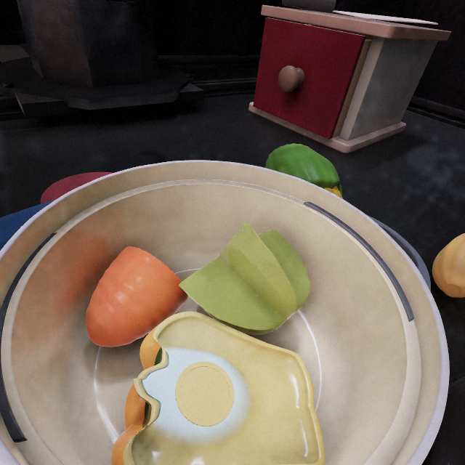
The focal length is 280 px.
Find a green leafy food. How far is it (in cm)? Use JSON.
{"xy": [245, 274], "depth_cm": 10.4}
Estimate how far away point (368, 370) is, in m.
0.092
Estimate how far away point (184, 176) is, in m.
0.126
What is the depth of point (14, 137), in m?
0.244
